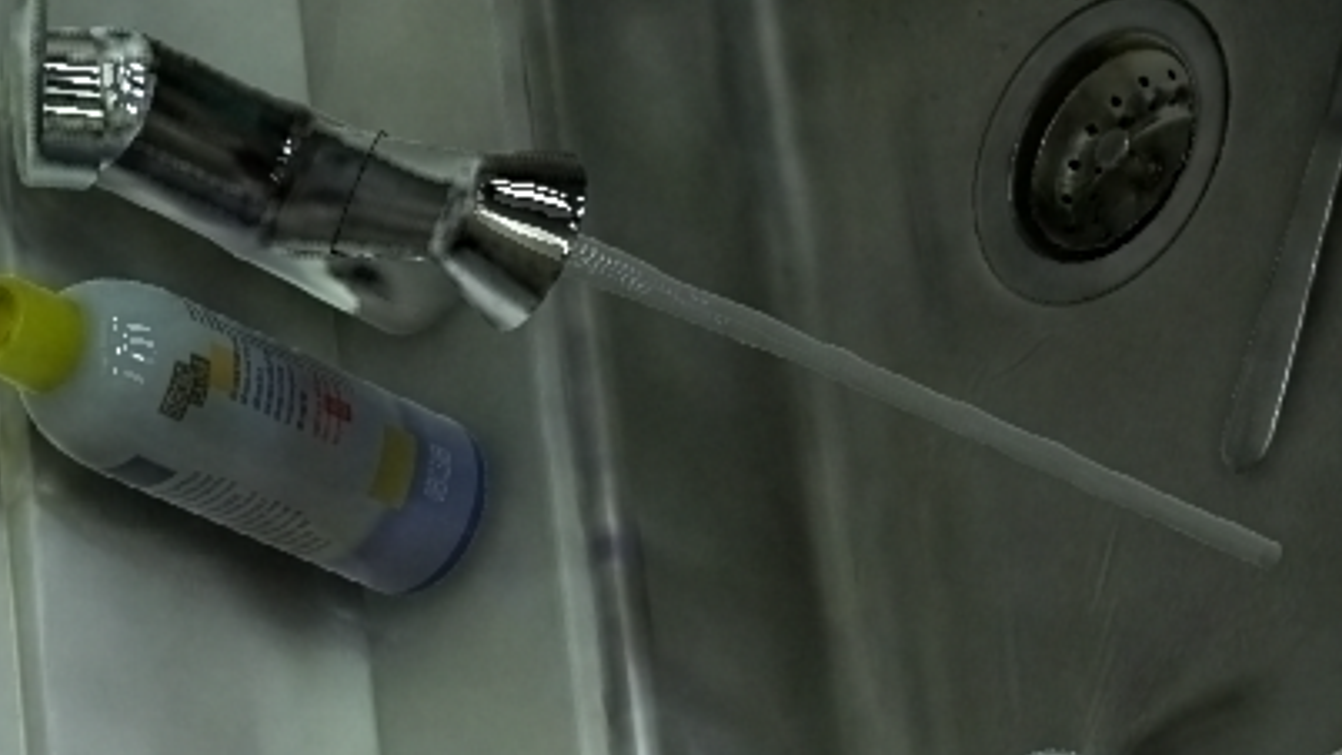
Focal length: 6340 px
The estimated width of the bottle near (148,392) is 0.06 meters.
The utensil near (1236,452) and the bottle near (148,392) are 0.36 meters apart.
